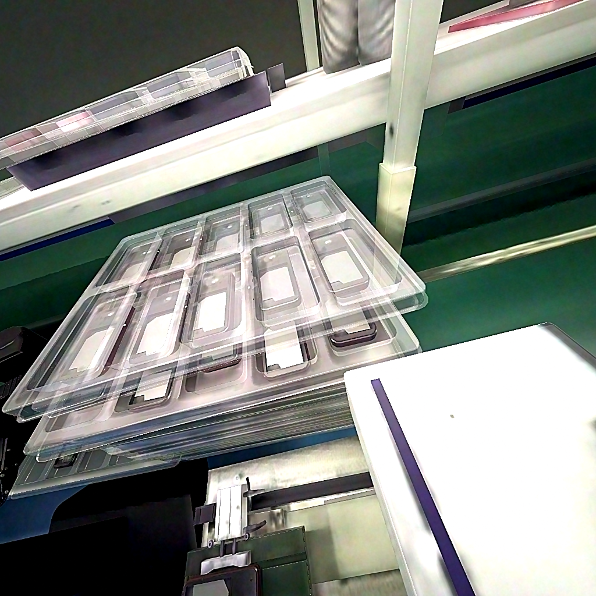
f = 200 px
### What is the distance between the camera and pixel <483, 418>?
12.0 centimeters

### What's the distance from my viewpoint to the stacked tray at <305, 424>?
33.3 centimeters

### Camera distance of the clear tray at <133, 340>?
25.1 centimeters

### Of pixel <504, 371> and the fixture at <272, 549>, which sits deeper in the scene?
The fixture at <272, 549>

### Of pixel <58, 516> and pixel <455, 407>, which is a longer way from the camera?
Pixel <58, 516>

